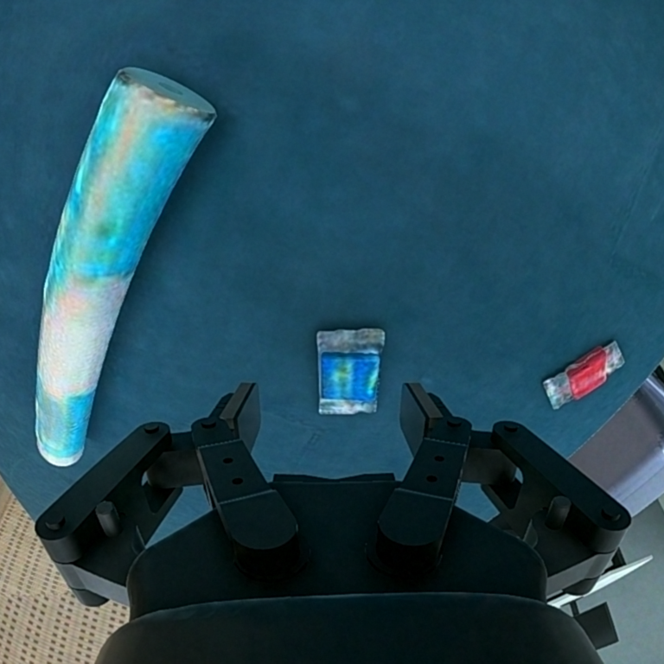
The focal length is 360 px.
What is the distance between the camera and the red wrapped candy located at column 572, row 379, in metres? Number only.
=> 0.230
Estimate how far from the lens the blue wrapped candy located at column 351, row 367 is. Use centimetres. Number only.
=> 20.7
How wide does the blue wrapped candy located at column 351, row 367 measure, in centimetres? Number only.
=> 3.7
